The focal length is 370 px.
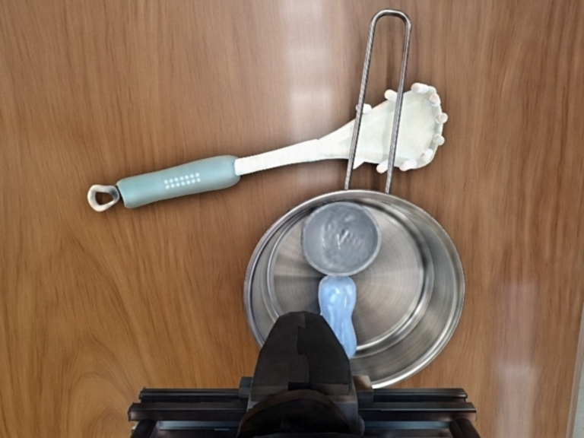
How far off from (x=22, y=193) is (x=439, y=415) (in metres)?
0.21

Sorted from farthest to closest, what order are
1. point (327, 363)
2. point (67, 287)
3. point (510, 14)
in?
point (67, 287) > point (510, 14) > point (327, 363)

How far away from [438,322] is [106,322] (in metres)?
0.17

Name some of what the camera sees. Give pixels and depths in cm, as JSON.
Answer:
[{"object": "scoop", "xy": [334, 226], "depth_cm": 18.2}, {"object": "spaghetti server", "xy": [201, 179], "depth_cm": 17.2}]

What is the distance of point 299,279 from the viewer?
19.1 centimetres

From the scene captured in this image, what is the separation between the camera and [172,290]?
19.6cm

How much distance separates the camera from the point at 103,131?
0.586 ft

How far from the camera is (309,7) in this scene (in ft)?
0.54

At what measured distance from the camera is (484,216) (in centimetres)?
18.4

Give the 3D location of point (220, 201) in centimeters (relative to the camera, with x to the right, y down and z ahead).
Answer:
(-3.5, -0.8, 18.5)

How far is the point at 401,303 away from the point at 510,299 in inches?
2.22

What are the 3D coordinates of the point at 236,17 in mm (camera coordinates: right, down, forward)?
(-25, -90, 167)

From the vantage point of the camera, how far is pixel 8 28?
169mm

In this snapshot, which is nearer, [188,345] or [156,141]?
[156,141]

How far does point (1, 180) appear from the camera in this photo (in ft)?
0.61

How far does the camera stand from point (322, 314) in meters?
0.18

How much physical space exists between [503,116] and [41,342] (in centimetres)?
26.4

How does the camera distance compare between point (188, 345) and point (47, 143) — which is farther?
point (188, 345)
